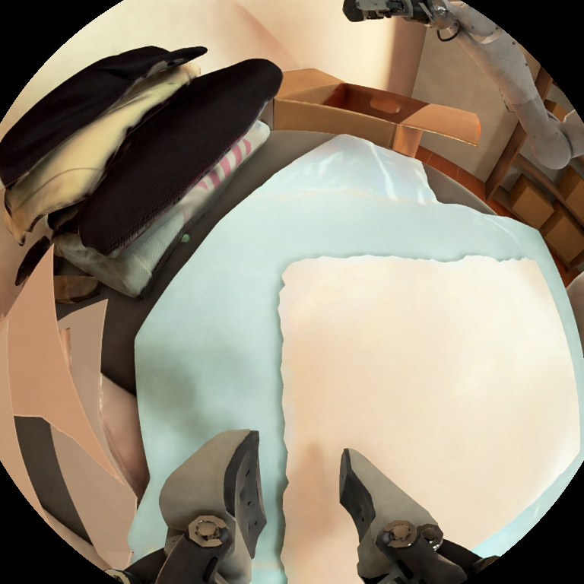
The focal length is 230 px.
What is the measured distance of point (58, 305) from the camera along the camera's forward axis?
0.464 ft

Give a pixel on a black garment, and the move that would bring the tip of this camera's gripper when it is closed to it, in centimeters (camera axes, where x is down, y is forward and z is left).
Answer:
[170,60], offset (-24.7, 1.6, 9.8)

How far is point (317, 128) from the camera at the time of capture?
336 mm

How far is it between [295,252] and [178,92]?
0.661 ft

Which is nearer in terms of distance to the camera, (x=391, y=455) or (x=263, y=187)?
(x=391, y=455)

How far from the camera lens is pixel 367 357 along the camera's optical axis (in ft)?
0.39

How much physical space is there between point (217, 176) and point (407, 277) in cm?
17.9

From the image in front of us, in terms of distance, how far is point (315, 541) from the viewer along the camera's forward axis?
0.226ft

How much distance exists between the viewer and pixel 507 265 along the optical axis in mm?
151

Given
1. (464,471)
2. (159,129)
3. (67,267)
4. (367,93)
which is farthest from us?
(367,93)

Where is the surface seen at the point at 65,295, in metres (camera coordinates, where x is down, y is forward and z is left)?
(0.003, 0.134, 0.197)

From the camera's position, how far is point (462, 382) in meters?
0.11

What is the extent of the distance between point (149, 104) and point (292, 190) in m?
0.15

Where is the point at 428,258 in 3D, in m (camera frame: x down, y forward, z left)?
(-0.025, 0.154, -0.103)

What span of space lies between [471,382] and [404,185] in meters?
0.19

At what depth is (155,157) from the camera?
0.11 m

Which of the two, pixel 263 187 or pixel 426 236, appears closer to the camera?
pixel 426 236

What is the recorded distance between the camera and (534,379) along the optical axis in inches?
3.99
